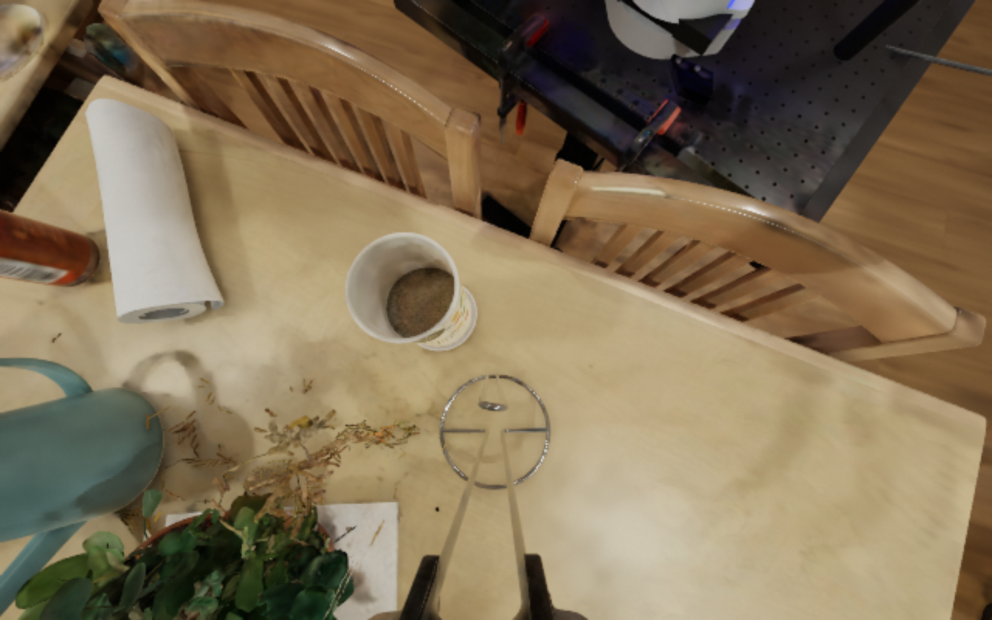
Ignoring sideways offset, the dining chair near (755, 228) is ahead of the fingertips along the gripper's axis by nineteen centimetres.
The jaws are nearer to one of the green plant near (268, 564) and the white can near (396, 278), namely the green plant.
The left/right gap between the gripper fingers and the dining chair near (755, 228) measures twenty-eight centimetres to the right.
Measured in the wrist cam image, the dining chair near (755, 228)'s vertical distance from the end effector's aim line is twenty-two centimetres up.
